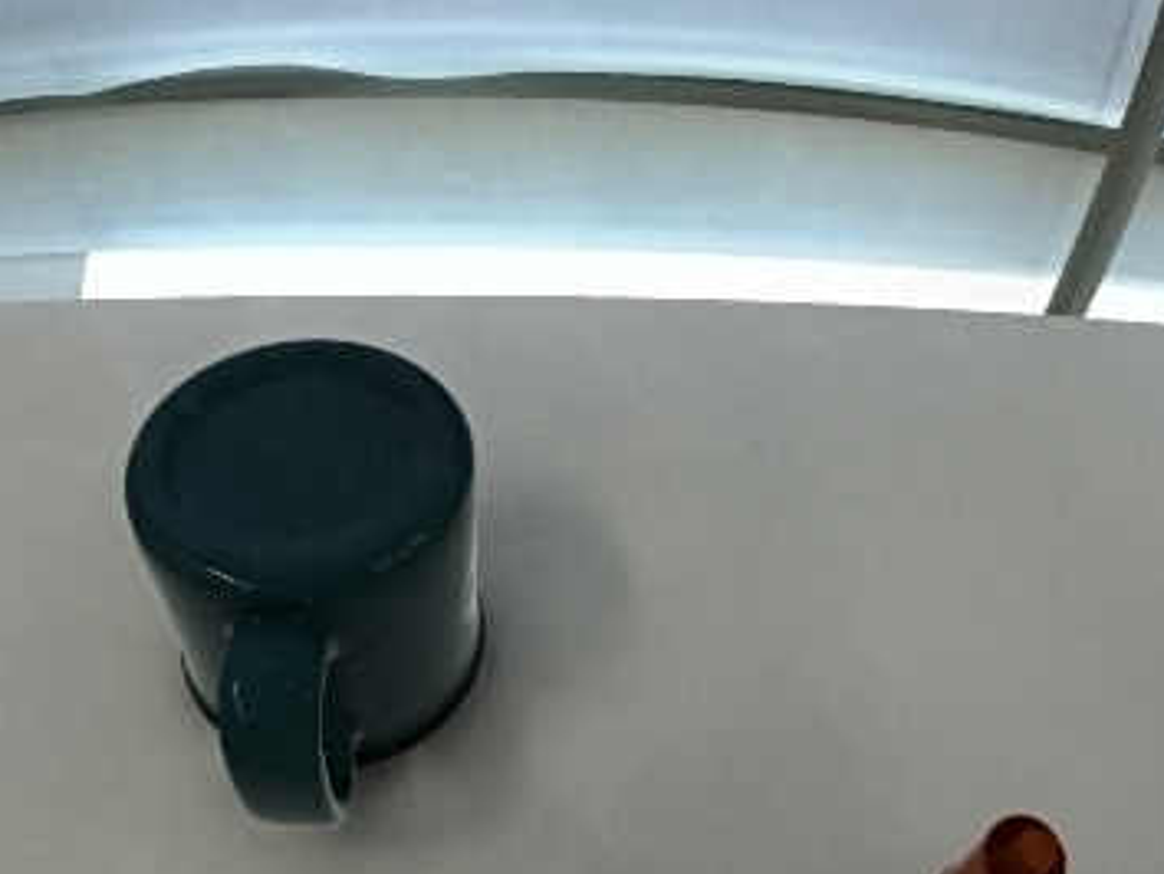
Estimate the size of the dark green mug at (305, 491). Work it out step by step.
Actual size ~ 13.0 cm
Endpoints: (254, 348), (399, 755)
Size in the image = sqrt((399 - 254)**2 + (755 - 348)**2) = 432 px
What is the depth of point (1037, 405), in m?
0.385
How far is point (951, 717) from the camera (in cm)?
26.9
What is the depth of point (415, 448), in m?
0.238
